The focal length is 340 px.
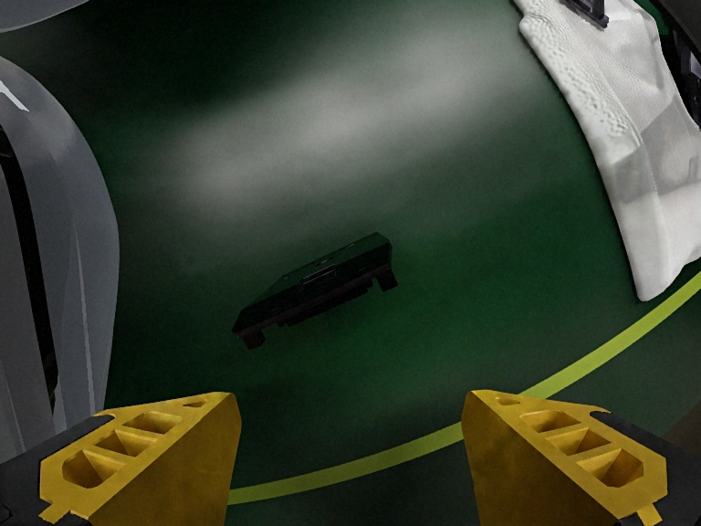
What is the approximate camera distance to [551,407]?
6.7 cm

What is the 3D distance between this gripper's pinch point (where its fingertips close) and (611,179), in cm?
13.1

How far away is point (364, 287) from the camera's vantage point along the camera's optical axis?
0.071 meters

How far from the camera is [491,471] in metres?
0.067

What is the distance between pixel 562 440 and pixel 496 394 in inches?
1.05

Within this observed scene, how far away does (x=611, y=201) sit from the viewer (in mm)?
114

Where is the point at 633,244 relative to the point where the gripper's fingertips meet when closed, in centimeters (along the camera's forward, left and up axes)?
(2.3, -12.2, 4.9)

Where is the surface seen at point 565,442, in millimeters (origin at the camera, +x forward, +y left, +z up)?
(54, -44, -37)

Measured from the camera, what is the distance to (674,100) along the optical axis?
0.095 meters

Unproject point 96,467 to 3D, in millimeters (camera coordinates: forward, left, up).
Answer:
(45, 48, -39)

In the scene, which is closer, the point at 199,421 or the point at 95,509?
the point at 95,509

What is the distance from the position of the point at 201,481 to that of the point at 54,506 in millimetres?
39

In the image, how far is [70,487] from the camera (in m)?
0.032

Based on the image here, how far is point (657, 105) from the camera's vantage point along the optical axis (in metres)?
0.096

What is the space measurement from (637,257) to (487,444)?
110mm

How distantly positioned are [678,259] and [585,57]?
0.094 m

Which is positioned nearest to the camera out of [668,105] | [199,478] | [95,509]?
[95,509]

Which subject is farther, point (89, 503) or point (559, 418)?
point (559, 418)

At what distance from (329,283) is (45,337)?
0.131m

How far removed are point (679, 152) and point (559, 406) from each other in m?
0.126

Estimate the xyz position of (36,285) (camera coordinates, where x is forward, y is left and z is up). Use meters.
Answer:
(0.090, 0.116, -0.008)

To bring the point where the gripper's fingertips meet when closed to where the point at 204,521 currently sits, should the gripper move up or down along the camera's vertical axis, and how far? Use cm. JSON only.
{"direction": "down", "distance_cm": 1.9}

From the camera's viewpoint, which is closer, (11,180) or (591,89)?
(11,180)

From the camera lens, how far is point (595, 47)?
10.2 cm

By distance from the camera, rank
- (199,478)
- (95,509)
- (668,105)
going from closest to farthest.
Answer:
(95,509)
(199,478)
(668,105)

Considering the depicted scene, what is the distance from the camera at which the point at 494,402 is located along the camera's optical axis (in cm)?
7.5

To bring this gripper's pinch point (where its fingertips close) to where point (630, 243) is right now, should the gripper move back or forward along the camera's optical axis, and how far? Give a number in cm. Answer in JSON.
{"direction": "forward", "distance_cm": 2.5}
